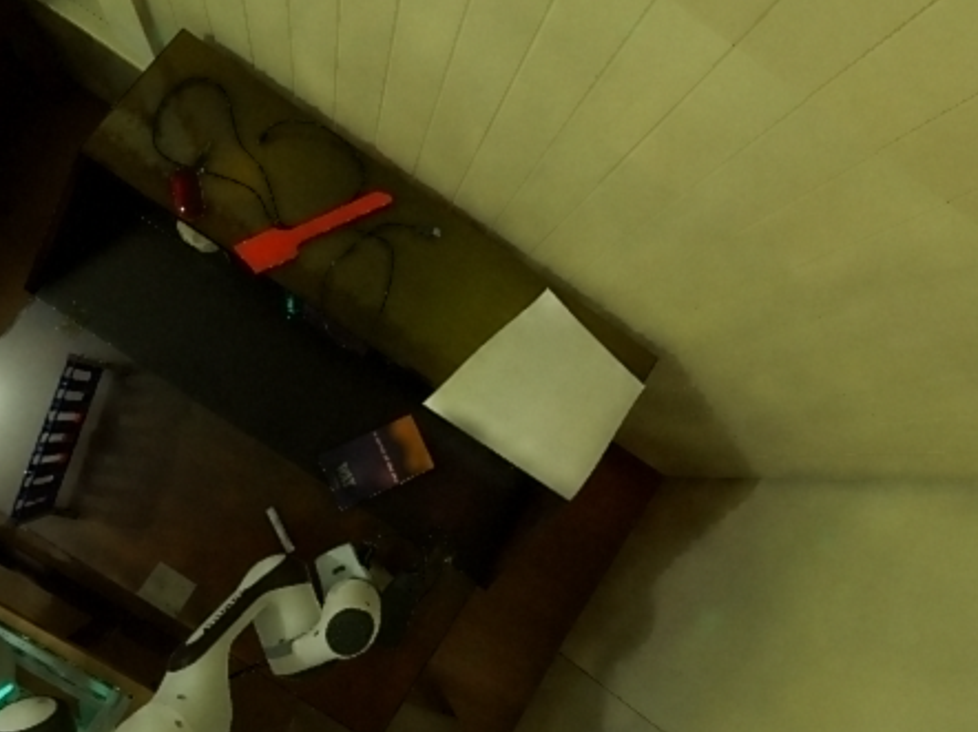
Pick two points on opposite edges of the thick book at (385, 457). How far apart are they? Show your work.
True span ~ 18.4 cm
Opposite edges: (329, 483), (422, 441)
Span in the image = sqrt((422 - 329)**2 + (483 - 441)**2) = 102 px
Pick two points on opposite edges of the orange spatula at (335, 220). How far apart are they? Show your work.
True span ~ 26.4 cm
Opposite edges: (243, 260), (391, 197)
Span in the image = sqrt((391 - 243)**2 + (260 - 197)**2) = 161 px
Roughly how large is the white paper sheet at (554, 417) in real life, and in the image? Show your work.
True span ~ 28.2 cm
Opposite edges: (484, 345), (598, 462)
Span in the image = sqrt((598 - 484)**2 + (462 - 345)**2) = 163 px
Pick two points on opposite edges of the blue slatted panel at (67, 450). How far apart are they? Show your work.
True span ~ 27.2 cm
Opposite edges: (42, 517), (101, 360)
Span in the image = sqrt((101 - 42)**2 + (517 - 360)**2) = 168 px
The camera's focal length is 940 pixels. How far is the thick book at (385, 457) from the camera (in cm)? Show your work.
Depth = focal length * true span / span in the image = 940 * 18.4 / 102 = 169.6 cm
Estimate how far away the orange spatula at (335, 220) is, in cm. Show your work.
Depth = focal length * true span / span in the image = 940 * 26.4 / 161 = 154.1 cm
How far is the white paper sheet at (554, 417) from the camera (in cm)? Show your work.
Depth = focal length * true span / span in the image = 940 * 28.2 / 163 = 162.6 cm
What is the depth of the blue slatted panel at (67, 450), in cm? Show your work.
Depth = focal length * true span / span in the image = 940 * 27.2 / 168 = 152.2 cm
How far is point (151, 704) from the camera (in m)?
1.187
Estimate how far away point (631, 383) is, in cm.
166.3
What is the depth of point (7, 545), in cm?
222.3
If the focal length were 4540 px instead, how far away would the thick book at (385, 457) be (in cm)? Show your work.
Depth = focal length * true span / span in the image = 4540 * 18.4 / 102 = 819.0 cm
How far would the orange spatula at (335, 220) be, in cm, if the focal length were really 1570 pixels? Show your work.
Depth = focal length * true span / span in the image = 1570 * 26.4 / 161 = 257.4 cm
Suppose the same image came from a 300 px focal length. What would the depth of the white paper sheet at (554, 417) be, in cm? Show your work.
Depth = focal length * true span / span in the image = 300 * 28.2 / 163 = 51.9 cm
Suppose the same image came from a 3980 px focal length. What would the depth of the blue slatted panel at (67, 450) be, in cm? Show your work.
Depth = focal length * true span / span in the image = 3980 * 27.2 / 168 = 644.4 cm
